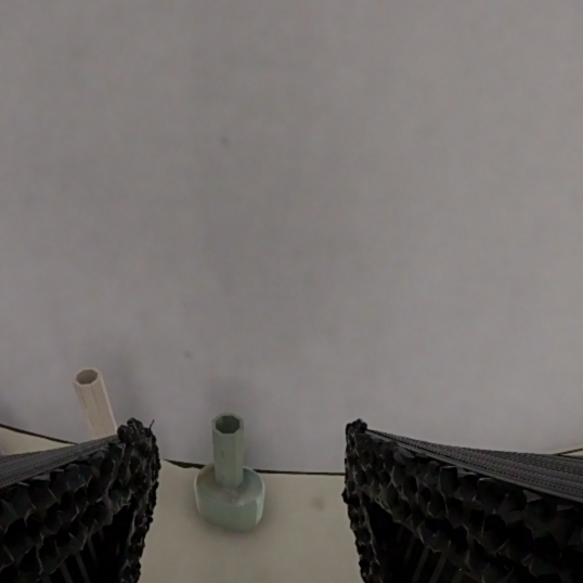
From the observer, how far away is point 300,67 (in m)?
0.108

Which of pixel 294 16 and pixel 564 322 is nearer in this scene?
pixel 294 16

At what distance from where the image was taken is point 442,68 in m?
0.108

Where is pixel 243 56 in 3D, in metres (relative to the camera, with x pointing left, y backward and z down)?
(0.014, -0.106, -0.075)

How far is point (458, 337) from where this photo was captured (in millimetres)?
159

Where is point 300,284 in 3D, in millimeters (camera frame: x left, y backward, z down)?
(-4, -145, -3)

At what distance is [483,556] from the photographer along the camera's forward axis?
0.033 metres

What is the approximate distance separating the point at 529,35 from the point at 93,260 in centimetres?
19.1

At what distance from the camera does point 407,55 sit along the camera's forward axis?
0.106 meters

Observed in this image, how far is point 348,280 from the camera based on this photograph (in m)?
0.145

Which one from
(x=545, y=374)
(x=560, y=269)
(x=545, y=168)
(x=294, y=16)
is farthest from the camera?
(x=545, y=374)

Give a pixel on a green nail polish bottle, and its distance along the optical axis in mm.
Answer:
[235, 497], 152 mm

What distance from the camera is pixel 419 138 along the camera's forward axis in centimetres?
11.9

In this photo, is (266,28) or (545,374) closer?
(266,28)

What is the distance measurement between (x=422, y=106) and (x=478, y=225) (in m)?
0.050

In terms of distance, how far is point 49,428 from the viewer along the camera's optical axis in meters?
0.191

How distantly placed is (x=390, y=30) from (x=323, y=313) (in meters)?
0.108

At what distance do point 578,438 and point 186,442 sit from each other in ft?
0.868
